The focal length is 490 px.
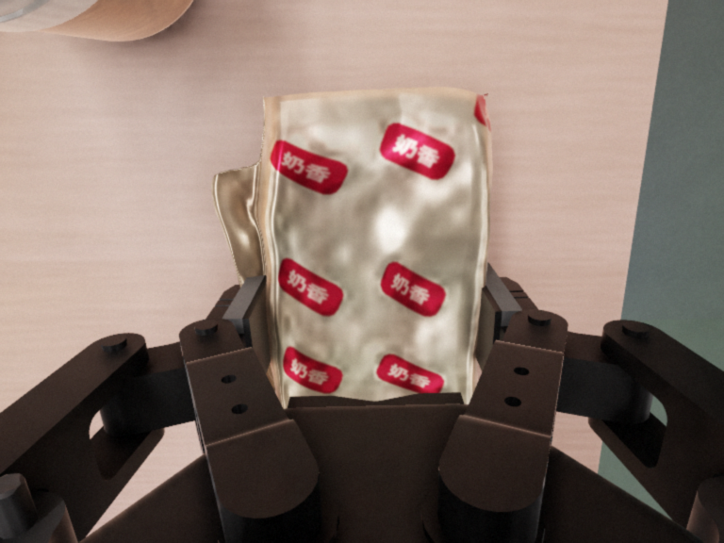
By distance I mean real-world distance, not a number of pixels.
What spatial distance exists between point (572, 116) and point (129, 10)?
147mm

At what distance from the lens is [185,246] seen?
197mm

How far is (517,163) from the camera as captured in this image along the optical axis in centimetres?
18.4

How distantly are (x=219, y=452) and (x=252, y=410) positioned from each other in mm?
12

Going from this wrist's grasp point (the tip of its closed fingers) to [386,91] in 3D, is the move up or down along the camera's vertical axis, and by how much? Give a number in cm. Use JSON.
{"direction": "up", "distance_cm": 5.3}

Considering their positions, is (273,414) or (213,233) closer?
(273,414)

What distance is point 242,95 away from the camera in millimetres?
175

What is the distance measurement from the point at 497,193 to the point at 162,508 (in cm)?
15.8

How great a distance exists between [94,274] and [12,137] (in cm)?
5.8

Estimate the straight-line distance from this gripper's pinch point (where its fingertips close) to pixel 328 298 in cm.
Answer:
2.4

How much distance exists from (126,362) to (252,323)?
30 mm

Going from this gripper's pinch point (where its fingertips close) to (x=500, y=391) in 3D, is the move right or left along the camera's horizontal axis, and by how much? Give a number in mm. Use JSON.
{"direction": "right", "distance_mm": 19}

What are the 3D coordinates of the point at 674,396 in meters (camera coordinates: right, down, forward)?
(0.054, 0.022, 0.085)

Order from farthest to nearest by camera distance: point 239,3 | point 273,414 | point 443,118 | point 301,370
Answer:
point 239,3 > point 301,370 > point 443,118 > point 273,414

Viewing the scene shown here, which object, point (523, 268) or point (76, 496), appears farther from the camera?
point (523, 268)

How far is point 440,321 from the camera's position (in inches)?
5.24

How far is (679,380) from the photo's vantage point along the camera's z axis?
86mm

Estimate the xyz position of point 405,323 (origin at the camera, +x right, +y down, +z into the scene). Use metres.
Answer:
(0.012, 0.014, 0.135)

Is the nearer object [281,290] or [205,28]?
[281,290]

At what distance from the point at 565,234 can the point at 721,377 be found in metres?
0.11

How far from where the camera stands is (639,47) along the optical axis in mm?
169

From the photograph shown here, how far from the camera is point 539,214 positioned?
0.627ft

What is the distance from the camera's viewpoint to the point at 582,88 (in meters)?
0.17

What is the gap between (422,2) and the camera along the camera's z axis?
164 mm

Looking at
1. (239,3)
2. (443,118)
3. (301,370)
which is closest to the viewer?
(443,118)

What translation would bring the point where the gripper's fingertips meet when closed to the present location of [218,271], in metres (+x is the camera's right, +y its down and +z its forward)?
(-0.062, -0.008, 0.048)

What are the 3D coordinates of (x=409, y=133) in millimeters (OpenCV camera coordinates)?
(12, -34, 119)
